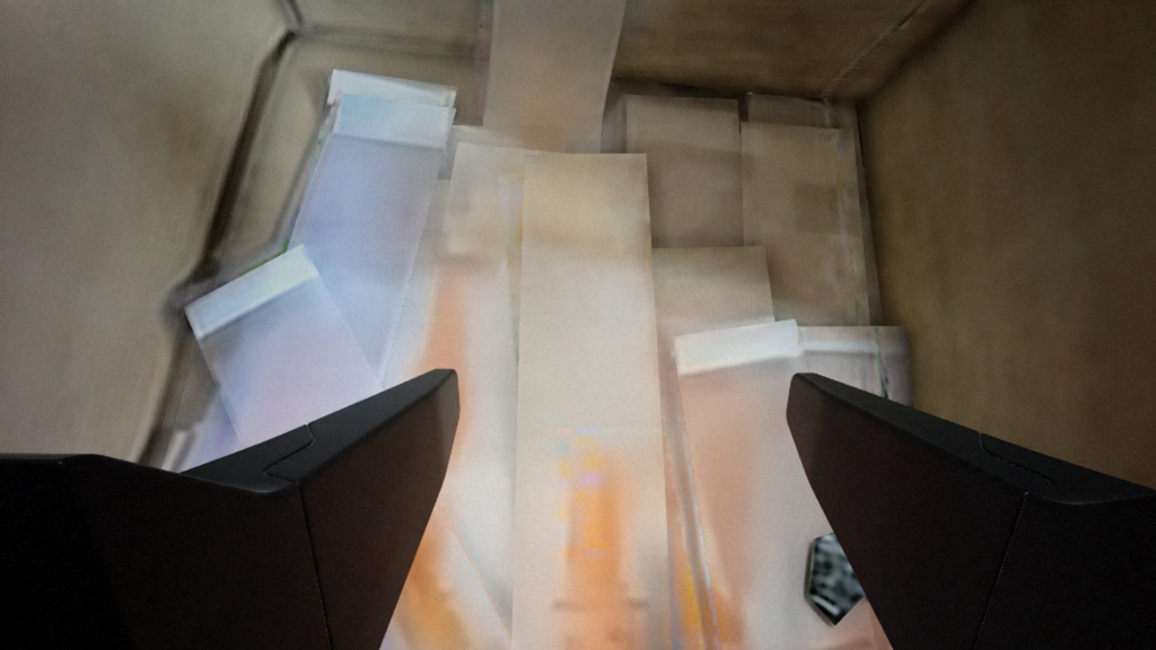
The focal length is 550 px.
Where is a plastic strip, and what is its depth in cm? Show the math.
Position in the image: (605, 348)
Opposite edges: (518, 401), (660, 401)
Apparent span = 660 − 518 = 142 px
Actual span ≈ 4.6 cm
Distance = focal length × actual span ÷ apparent span = 550 × 4.6 ÷ 142 = 17.8 cm
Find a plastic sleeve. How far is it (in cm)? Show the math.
Position in the image: (365, 211)
Opposite edges: (298, 217), (417, 249)
Apparent span = √((417 − 298)² + (249 − 217)²) = 123 px
Actual span ≈ 4.6 cm
Distance = focal length × actual span ÷ apparent span = 550 × 4.6 ÷ 123 = 20.6 cm
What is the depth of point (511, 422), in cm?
18.0
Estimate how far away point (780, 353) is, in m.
0.185
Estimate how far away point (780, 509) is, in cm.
17.1
